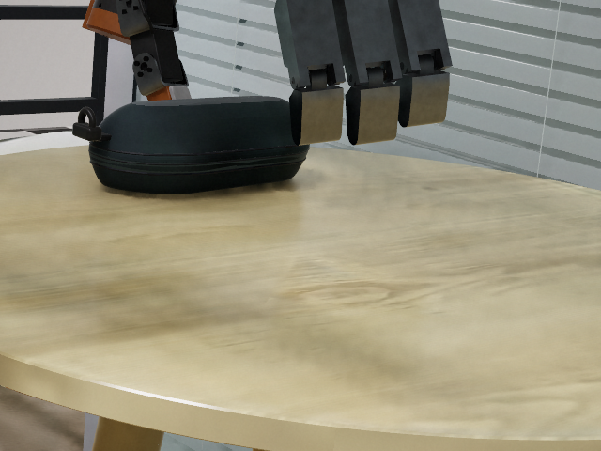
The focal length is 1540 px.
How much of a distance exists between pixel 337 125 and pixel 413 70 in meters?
0.06

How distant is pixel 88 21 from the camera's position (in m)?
1.31

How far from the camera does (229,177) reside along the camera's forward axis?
1.02 metres

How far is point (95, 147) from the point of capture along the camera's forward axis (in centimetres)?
99.2

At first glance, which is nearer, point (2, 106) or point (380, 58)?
point (380, 58)

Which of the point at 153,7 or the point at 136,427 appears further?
the point at 153,7

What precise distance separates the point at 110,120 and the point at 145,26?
12.5 centimetres

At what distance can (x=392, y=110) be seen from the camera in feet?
3.29

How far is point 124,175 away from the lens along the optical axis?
98.5 centimetres

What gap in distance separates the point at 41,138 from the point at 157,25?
66.29 inches

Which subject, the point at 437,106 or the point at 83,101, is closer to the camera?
the point at 437,106

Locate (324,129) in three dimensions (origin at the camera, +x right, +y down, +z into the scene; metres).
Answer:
(0.015, -0.062, 0.988)

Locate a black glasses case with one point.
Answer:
(231, 135)

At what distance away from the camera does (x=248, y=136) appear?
102.6 cm

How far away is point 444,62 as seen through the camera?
101.1 cm

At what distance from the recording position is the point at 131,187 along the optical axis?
0.99m

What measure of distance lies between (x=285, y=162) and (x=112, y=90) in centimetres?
63.5

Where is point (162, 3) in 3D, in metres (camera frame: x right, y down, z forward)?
(-0.099, -0.160, 1.110)
